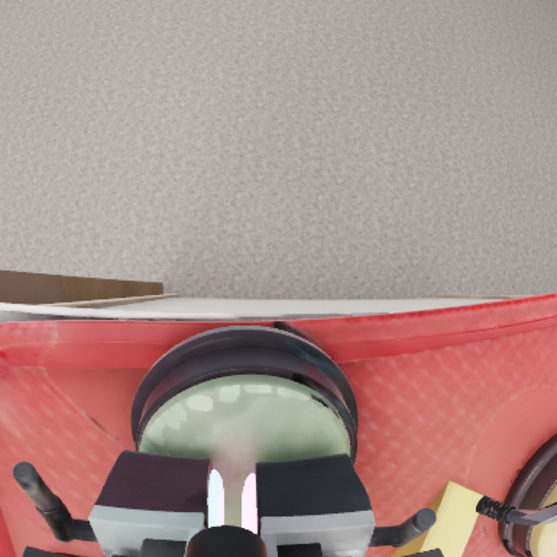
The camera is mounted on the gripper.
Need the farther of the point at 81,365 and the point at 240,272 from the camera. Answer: point at 240,272
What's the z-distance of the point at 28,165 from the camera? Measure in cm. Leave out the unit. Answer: 84.8
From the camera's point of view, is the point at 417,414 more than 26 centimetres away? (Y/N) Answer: N
